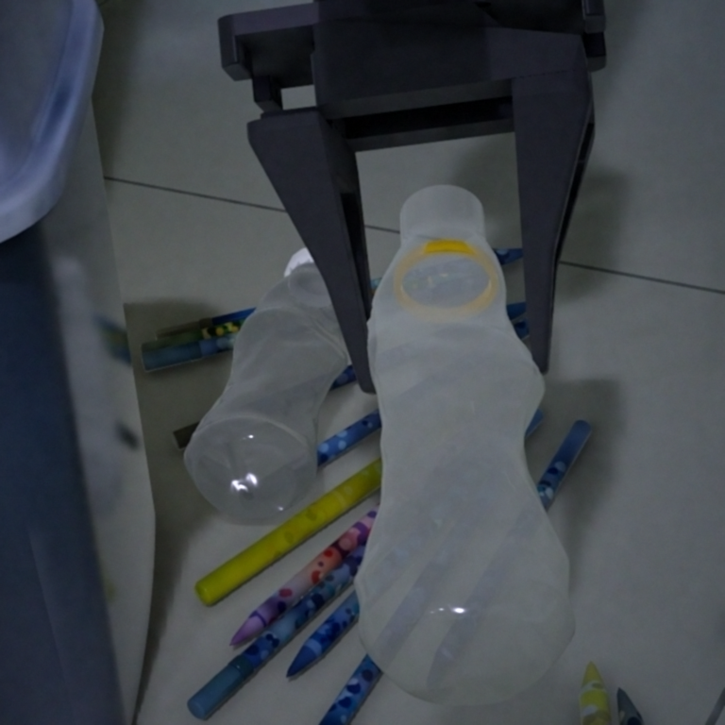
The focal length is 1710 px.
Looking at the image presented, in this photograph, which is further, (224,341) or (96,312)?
(224,341)

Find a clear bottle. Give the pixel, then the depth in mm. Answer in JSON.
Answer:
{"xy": [495, 611], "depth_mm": 391}

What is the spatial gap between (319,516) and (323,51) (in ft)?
0.869

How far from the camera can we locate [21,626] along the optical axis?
53.8 centimetres

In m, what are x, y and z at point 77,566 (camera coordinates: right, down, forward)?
(-0.089, 0.064, 0.534)

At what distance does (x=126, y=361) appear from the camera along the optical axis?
62.6cm

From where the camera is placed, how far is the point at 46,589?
1.742ft

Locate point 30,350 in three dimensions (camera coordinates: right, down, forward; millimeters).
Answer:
(-95, -3, 487)

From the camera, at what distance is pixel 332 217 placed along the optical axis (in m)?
0.450

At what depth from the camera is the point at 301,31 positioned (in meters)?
0.452

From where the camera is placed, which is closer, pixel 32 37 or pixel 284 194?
pixel 284 194

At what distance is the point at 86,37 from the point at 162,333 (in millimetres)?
266

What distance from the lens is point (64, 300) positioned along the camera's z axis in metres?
0.506

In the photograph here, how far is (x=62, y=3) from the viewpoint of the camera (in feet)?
1.802

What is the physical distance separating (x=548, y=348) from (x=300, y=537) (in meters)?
0.227

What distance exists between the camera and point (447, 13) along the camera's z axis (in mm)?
441

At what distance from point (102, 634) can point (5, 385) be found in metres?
0.109

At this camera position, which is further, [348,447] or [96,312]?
[348,447]
